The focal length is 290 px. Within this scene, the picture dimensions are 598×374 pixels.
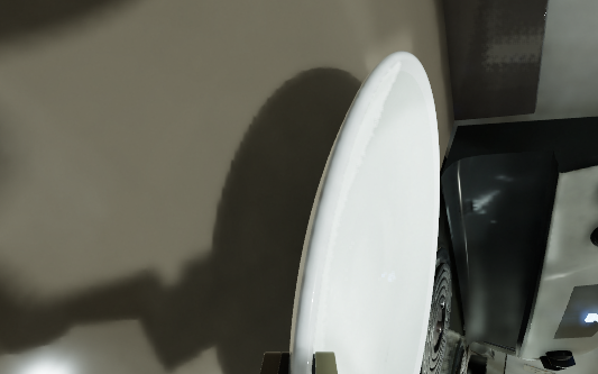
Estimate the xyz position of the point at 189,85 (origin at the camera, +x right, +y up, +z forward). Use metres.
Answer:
(-0.035, 0.032, 0.096)

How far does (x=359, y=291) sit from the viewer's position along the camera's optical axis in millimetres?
138

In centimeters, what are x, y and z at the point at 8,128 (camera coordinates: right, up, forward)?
(-6.0, 1.2, 6.5)

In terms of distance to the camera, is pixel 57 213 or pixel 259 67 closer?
pixel 57 213

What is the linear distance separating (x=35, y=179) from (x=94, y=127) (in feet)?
0.057

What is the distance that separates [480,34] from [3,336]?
0.457 meters

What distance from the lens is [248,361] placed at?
0.120m

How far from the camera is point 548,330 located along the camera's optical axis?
541 mm

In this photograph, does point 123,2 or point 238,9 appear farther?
point 238,9

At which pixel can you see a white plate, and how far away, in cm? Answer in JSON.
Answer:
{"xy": [366, 245], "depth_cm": 14.3}

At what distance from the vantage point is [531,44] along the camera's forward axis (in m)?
0.329

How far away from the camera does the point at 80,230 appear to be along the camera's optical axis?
7.5 centimetres

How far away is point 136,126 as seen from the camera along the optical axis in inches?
3.31

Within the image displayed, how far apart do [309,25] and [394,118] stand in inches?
2.40

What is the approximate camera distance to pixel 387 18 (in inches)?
8.52

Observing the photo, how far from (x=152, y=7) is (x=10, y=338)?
89 millimetres

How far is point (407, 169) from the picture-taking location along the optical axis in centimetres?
18.3

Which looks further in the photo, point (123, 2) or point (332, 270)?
point (332, 270)
